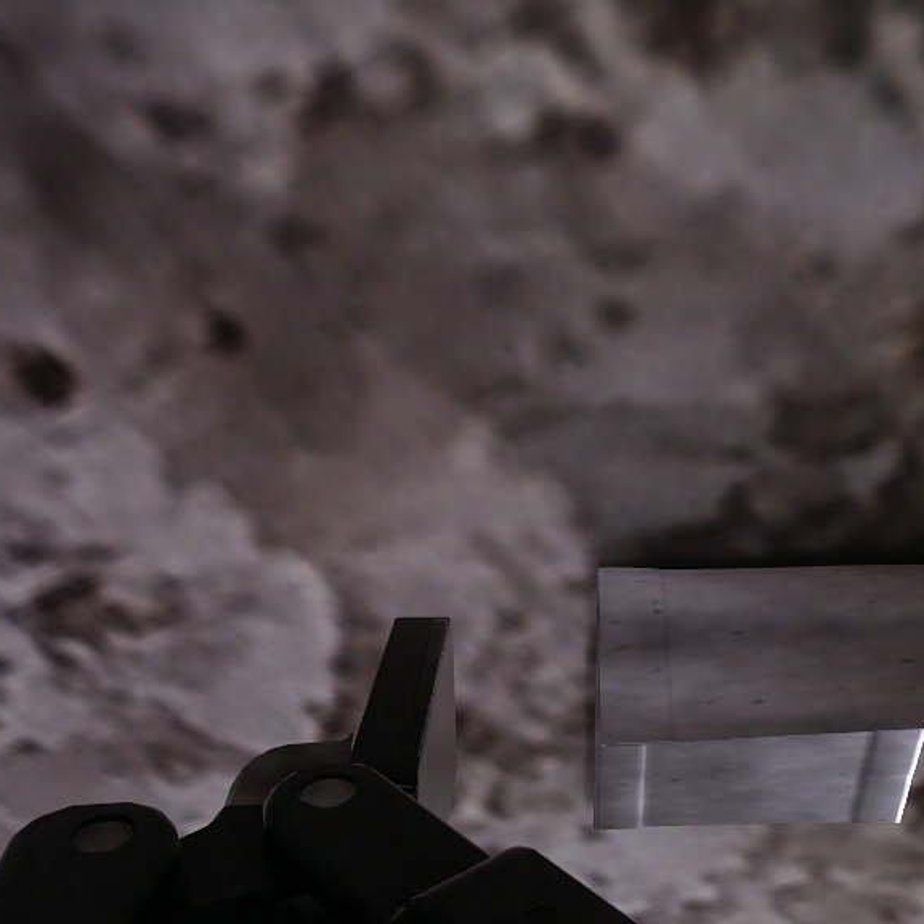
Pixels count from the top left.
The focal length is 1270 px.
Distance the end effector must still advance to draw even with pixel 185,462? 1.0 centimeters
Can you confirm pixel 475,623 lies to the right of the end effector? no
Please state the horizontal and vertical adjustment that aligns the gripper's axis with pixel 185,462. 8.1 centimeters left, 2.2 centimeters up
